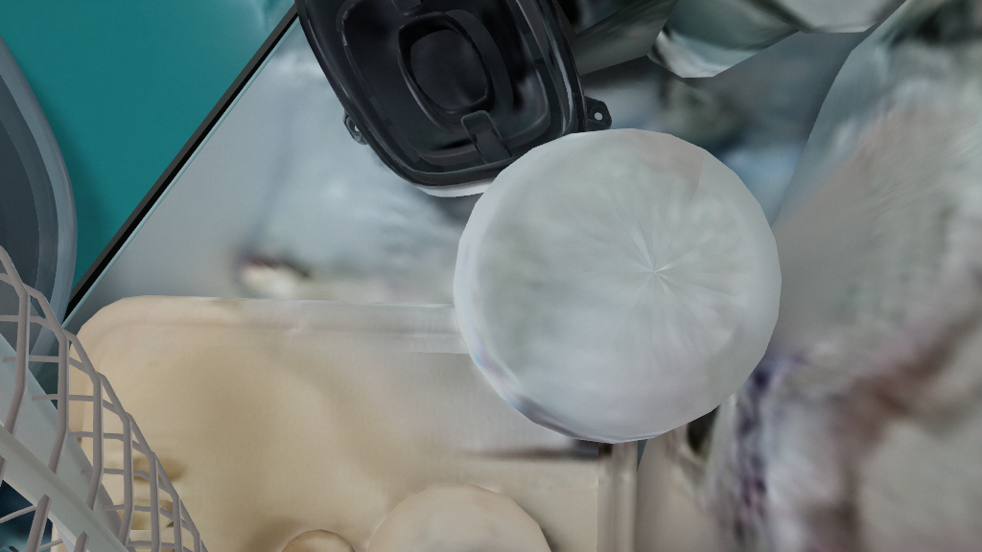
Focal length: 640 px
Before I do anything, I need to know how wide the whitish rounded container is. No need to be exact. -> 10 cm
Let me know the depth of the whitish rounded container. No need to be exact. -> 17 cm
